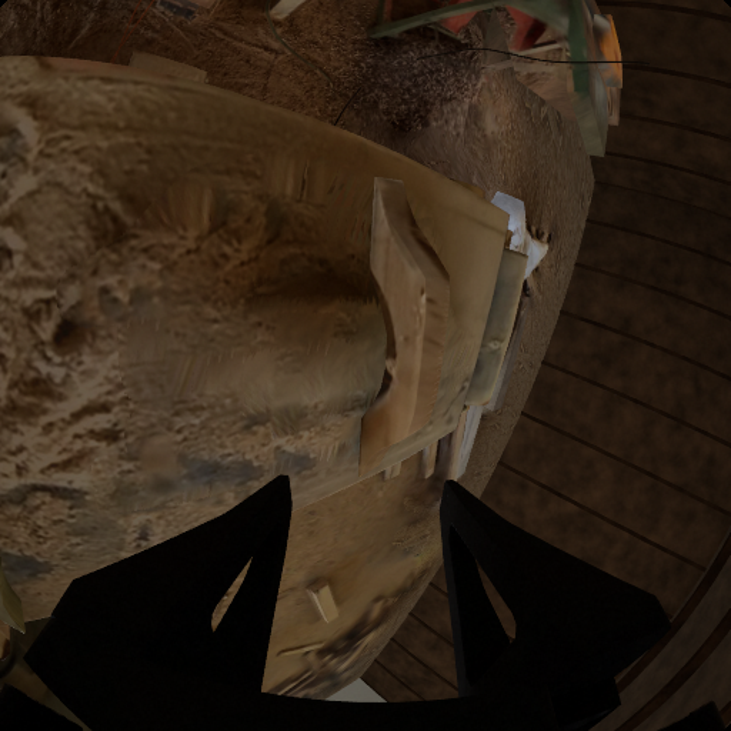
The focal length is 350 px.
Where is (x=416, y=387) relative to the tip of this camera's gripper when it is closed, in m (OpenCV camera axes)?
(0.025, -0.030, 0.064)

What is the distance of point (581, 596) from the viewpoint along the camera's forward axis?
39 mm

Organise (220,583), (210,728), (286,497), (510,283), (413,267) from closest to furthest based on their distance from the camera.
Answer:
(210,728), (220,583), (286,497), (413,267), (510,283)

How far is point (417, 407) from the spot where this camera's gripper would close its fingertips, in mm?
78

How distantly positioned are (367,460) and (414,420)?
0.054 m

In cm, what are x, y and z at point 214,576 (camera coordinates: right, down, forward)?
(-2.7, 3.7, 5.0)

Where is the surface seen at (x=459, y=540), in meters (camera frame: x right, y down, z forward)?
(0.027, 0.051, 0.092)

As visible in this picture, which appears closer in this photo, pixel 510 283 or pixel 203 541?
pixel 203 541

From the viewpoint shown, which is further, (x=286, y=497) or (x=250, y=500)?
(x=286, y=497)

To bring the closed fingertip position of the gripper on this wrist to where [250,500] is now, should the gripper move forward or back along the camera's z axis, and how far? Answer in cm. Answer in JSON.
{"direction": "back", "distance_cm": 2.7}

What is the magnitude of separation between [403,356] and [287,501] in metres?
0.095

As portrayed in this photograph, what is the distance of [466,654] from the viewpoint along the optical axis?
0.220 ft

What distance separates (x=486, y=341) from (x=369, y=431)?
174 mm

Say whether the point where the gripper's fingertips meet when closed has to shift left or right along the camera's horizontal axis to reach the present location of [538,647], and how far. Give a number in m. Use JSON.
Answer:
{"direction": "right", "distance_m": 0.027}

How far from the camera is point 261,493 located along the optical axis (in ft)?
0.284

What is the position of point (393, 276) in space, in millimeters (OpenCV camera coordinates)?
(13, -42, 163)

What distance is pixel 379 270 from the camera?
0.554ft

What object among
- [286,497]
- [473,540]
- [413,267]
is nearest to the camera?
[473,540]

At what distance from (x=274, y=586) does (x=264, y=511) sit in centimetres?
2.8

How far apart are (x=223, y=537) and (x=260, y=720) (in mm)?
41

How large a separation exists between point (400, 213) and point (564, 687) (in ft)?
0.591

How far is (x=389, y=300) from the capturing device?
0.170 metres

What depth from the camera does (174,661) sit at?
0.109 feet

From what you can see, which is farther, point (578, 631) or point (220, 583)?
point (220, 583)

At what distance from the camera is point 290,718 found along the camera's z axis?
0.024 m

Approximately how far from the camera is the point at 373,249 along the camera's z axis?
16.8 cm

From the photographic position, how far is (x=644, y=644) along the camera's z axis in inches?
1.16
